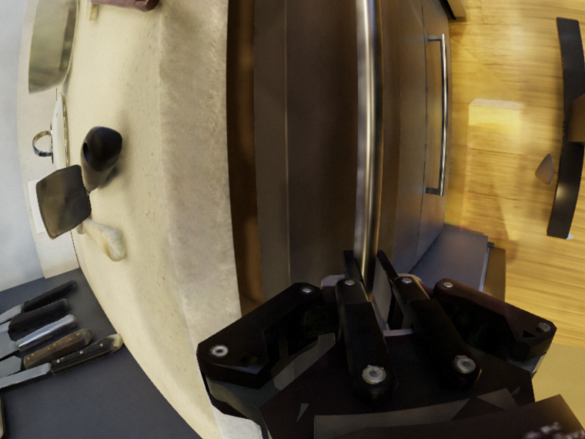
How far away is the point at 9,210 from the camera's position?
436 millimetres

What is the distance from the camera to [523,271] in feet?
2.327

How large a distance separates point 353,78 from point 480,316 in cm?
15.4

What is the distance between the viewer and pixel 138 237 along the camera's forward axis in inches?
6.33

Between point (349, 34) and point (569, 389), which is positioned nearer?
point (349, 34)

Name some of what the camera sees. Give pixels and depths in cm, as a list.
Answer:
- cleaver (64,324): 35.5 cm
- knife (31,306): 38.3 cm
- black spatula (71,196): 27.0 cm

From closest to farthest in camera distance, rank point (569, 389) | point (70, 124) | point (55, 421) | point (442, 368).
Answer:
1. point (442, 368)
2. point (55, 421)
3. point (70, 124)
4. point (569, 389)

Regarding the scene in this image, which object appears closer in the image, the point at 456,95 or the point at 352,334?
the point at 352,334

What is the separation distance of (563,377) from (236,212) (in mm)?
1261

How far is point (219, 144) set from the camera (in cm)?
14.1

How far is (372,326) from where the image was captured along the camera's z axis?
0.084m

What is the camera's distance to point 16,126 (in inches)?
16.29

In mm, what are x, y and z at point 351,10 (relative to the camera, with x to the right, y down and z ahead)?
(38, -139, 153)

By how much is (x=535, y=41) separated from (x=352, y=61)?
2.840 feet

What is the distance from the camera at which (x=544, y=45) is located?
0.496 m

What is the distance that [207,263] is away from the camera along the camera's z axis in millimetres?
149

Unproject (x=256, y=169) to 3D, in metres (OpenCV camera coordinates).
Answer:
(-0.019, -0.026, 0.150)

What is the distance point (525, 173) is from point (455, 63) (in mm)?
402
